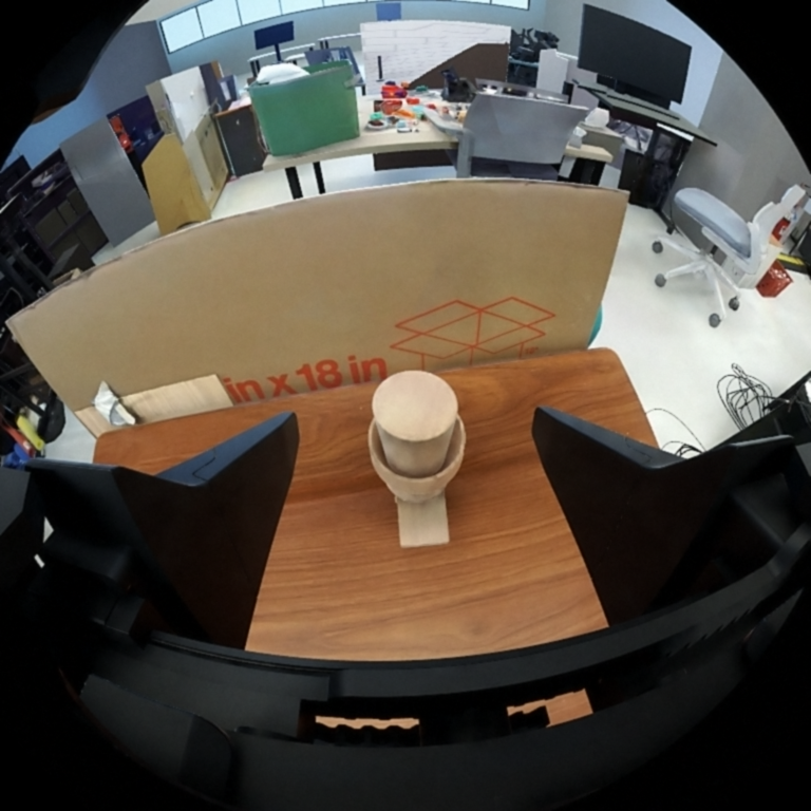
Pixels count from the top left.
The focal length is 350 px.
Prompt: Move the end effector until it points at the wooden rectangular block — how far in each direction, sideways and vertical (centimetres)? Leave out the unit. Positive means left and up.
Response: -1.0, -9.6

Prompt: which way to nudge the arm for point column 336, row 193, left or right
Response: left

Prompt: If the end effector wanted to touch the cardboard backdrop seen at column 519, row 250, how should it shift along each of its own axes (centimetres)? Leave out the unit. Count left and up and forward as positive.
Response: -9.4, 5.8, 17.9

Prompt: Along the gripper's axis, how far is point column 336, row 193 ahead of the jaws (centimetres)? Leave out the unit.
Response: 14.7

Prompt: Please tell me the depth of the wooden cylinder as seen from the camera. I need it in centimetres. Leave out the unit.
Response: 12.3

Prompt: is point column 494, row 307 more right than the gripper fingers
(yes/no)
Response: yes

Prompt: Distance the end effector must still advance to draw even with the wooden rectangular block (centimetres)? Leave out the unit.
Response: 5.3

